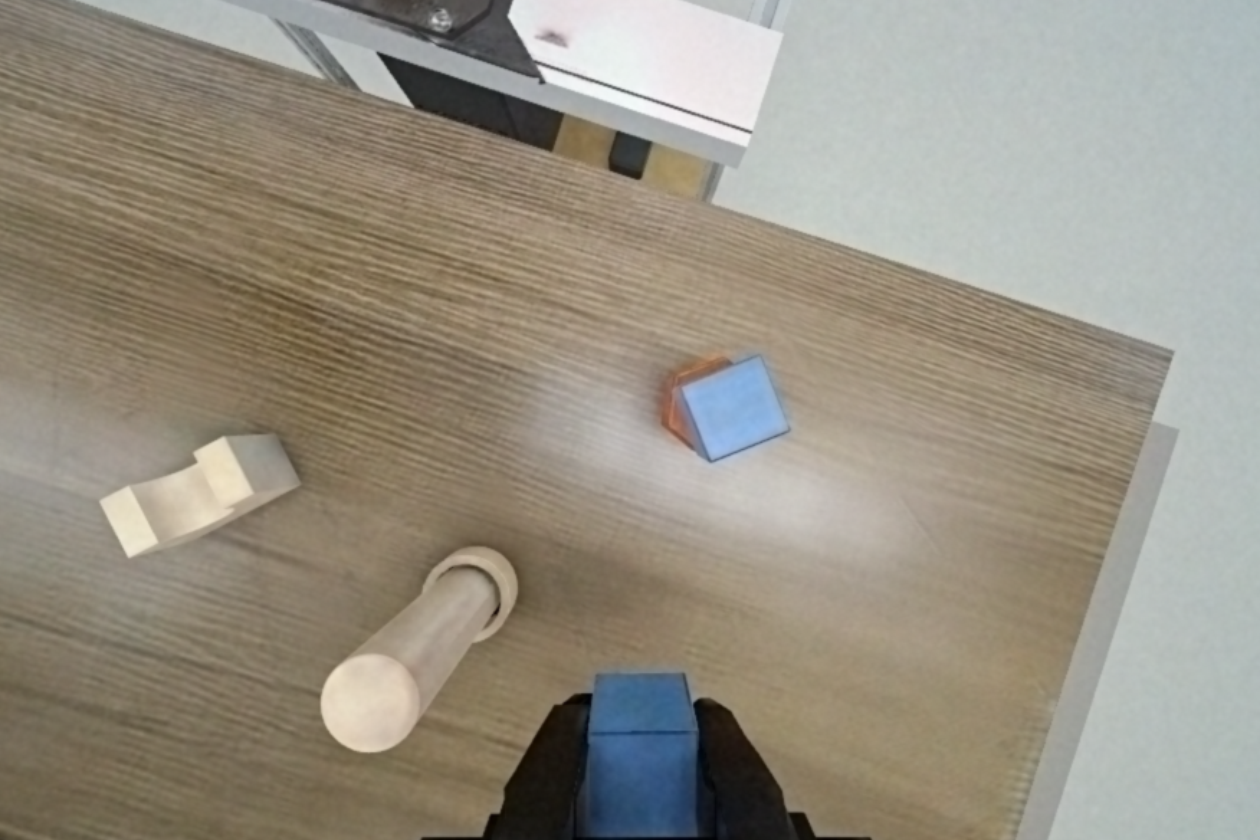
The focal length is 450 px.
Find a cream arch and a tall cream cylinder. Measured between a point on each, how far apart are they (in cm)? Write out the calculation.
Cream arch: pixel (265, 468), depth ≈ 20.5 cm
Tall cream cylinder: pixel (414, 640), depth ≈ 14.5 cm
Gap across the image ≈ 11.0 cm
Depth gap = 20.5 - 14.5 = 6.0 cm
Total distance = sqrt(gap across the image^2 + depth gap^2) = sqrt(11.0^2 + 6.0^2) = 12.5 cm
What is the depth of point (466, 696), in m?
0.222
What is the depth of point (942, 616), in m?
0.222
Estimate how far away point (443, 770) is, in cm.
22.2
